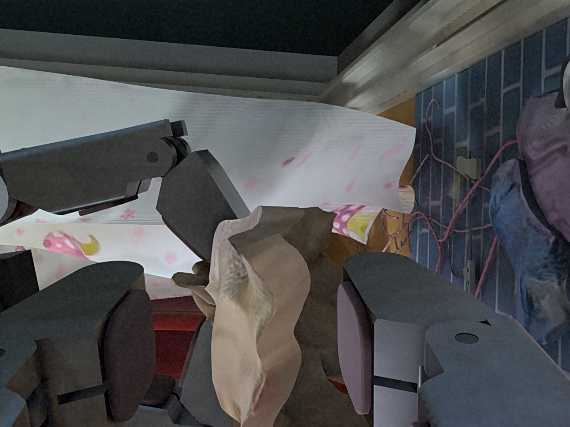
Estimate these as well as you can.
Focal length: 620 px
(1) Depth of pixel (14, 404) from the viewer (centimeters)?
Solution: The depth is 11 centimeters.
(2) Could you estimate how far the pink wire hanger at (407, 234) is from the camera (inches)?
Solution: About 33 inches from the camera.
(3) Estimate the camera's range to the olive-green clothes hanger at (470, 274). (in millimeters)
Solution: Maybe 673 millimeters.
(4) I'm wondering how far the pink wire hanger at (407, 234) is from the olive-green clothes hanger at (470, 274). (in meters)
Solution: Straight line: 0.18 meters.
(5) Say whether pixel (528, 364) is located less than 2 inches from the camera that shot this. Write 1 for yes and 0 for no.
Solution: 0
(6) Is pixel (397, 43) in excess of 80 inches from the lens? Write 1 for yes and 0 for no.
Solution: 0
